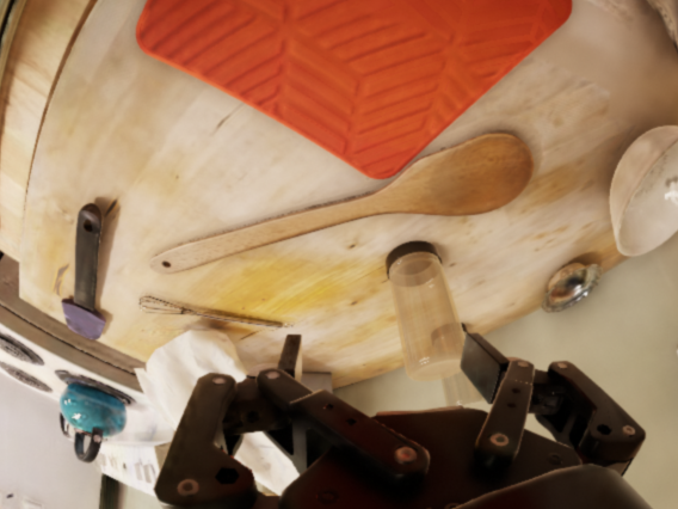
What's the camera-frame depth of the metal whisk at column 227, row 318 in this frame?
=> 0.313m.
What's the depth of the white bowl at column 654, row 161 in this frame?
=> 0.129m.
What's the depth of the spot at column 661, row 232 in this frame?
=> 0.194m.
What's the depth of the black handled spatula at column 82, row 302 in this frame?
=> 0.279m.
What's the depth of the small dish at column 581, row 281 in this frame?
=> 0.305m.
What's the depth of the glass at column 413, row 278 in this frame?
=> 0.230m.
